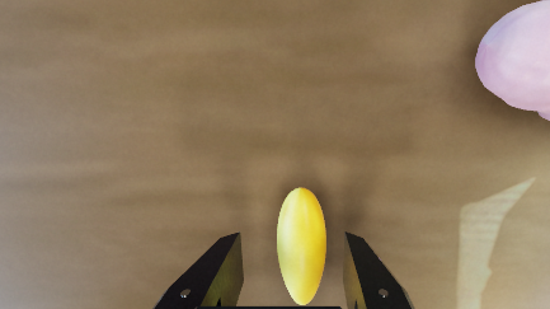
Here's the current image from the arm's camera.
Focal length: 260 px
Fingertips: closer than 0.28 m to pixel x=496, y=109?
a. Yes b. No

a

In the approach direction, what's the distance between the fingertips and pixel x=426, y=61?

0.015 m

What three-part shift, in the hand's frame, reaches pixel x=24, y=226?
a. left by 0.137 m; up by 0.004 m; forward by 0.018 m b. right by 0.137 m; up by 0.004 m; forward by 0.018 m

a

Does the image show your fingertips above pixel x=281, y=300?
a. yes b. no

a

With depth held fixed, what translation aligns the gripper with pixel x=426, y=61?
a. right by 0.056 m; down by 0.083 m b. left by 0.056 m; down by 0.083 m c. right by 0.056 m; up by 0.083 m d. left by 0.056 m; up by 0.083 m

c

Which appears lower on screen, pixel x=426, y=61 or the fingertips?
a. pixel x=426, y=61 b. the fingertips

b

